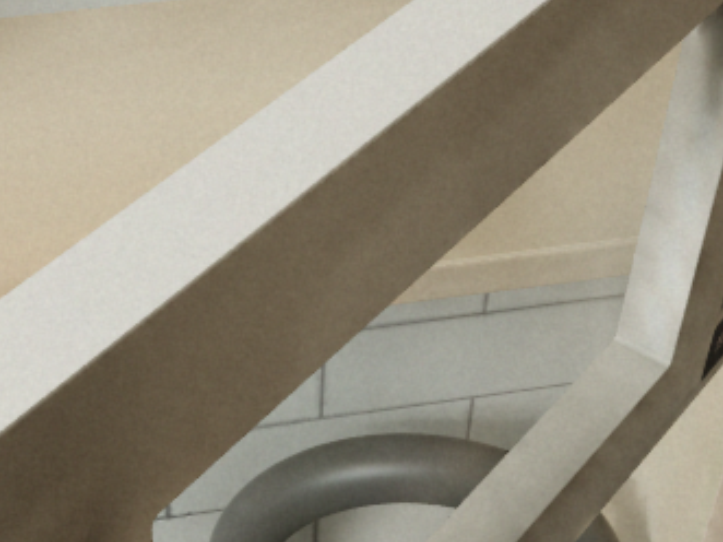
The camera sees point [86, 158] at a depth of 32.7 centimeters.
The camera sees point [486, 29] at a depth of 14.8 centimeters.
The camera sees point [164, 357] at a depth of 12.3 centimeters.
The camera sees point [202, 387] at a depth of 13.0 centimeters.
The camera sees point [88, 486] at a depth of 12.2 centimeters.
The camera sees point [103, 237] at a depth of 12.4 centimeters.
